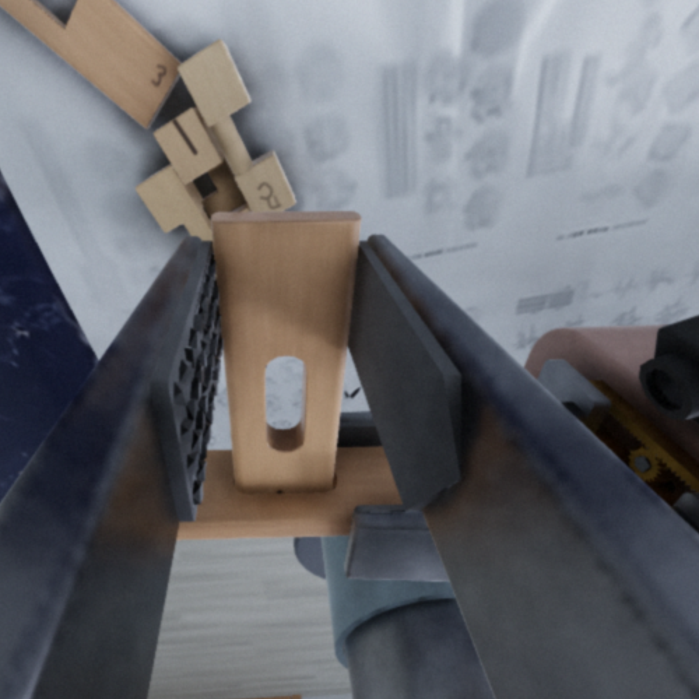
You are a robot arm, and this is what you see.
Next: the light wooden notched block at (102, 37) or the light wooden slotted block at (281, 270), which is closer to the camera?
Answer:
The light wooden slotted block is the nearer one.
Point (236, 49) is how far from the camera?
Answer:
I'd estimate 6.5 inches.
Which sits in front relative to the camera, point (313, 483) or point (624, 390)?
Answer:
The closer one is point (313, 483).
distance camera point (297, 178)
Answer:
Maybe 7.7 inches.
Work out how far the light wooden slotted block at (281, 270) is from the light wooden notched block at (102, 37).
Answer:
It's about 5.8 inches.
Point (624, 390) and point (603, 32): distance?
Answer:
Roughly 5.8 inches.
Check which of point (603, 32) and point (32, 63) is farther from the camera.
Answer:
Looks like point (603, 32).
